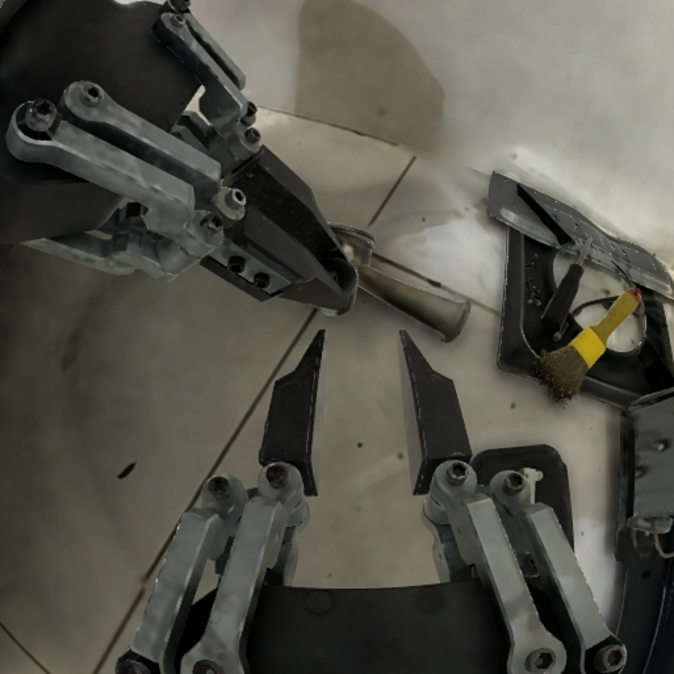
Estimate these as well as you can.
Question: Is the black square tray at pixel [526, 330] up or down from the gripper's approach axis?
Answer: down

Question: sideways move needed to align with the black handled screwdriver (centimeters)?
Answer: 19.6 right

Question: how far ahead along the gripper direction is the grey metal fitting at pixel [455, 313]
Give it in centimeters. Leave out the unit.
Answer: 9.0

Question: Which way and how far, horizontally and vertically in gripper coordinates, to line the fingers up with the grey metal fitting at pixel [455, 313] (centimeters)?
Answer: 6.6 right, 5.7 down

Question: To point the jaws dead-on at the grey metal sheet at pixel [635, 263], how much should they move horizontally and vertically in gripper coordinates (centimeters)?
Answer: 31.3 right, 6.4 down

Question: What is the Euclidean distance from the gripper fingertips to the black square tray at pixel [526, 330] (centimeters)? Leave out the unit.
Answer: 19.4

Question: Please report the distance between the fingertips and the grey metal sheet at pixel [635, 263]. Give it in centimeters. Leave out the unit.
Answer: 37.0

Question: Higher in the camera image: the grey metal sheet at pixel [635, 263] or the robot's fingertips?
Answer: the grey metal sheet at pixel [635, 263]

